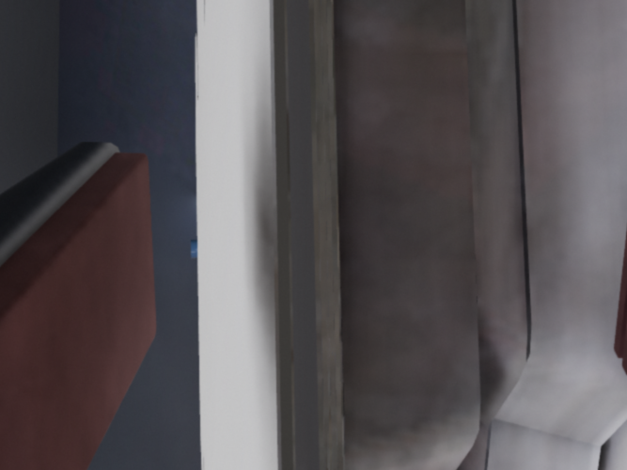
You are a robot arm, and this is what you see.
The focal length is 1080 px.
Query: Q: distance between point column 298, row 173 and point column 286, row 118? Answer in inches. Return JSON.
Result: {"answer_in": 0.8}
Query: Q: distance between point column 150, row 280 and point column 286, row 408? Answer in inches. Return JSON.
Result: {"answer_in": 1.4}
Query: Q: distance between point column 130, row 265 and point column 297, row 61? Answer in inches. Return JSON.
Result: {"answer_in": 2.4}
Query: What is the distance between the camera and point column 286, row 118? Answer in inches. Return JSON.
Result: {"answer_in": 5.2}
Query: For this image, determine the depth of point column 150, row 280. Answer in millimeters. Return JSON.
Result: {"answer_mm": 108}
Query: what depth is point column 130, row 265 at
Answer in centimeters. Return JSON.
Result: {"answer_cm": 9.9}
